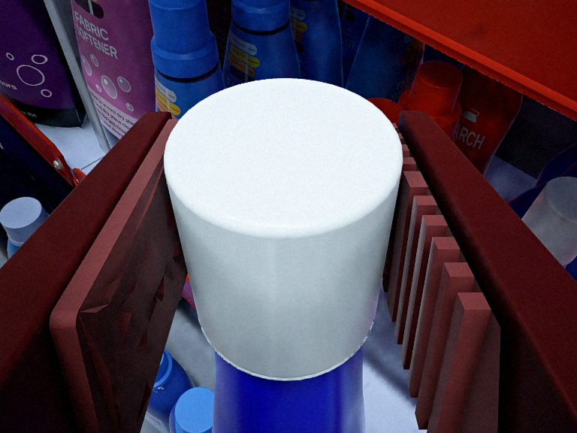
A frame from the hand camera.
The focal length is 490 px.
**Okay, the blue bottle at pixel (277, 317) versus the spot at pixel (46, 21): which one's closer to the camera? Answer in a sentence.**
The blue bottle at pixel (277, 317) is in front.

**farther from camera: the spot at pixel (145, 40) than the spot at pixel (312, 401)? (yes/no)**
yes

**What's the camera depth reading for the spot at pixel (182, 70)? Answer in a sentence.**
It's about 27.4 cm away.

